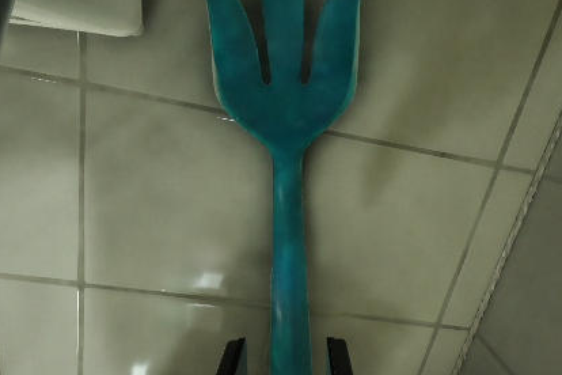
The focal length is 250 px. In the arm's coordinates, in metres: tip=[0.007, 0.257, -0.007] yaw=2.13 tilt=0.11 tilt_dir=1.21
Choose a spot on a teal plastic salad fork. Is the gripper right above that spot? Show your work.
Teal plastic salad fork: pixel (285, 116)
Where the gripper would land: (286, 291)
Gap right in the image ≈ 0.001 m
Gap up in the image ≈ 0.089 m
Image right, in the arm's axes = (cos(yaw), sin(yaw)) = (cos(2.13), sin(2.13)) = (-0.531, 0.848)
Image up, in the arm's axes = (-sin(yaw), cos(yaw)) = (-0.848, -0.531)
Move = gap right * image right + gap up * image up = 0.001 * (-0.531, 0.848) + 0.089 * (-0.848, -0.531) = (-0.076, -0.046) m
Goal = tip + move = (0.007, 0.257) + (-0.076, -0.046) = (-0.069, 0.211) m
Distance to move = sqrt((-0.076)^2 + (-0.046)^2) = 0.089 m
Lined up (within 0.02 m)? 0.089 >= 0.02, so no
